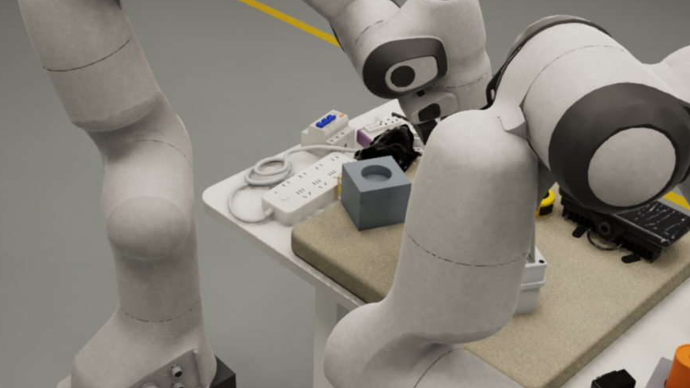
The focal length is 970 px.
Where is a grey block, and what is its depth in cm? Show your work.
Pixel: (375, 178)
Edges: (370, 158), (381, 226)
Apparent size = √((381 − 370)² + (226 − 158)²) = 69 px
Real size ≈ 12.0 cm
Depth = focal length × real size / apparent size = 970 × 12.0 / 69 = 168.7 cm
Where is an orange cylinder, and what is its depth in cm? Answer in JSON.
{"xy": [680, 382], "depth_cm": 128.8}
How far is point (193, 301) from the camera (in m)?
1.309
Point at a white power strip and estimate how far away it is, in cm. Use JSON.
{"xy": [291, 191], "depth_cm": 175.3}
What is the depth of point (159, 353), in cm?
130.2
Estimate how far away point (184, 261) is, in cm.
125.0
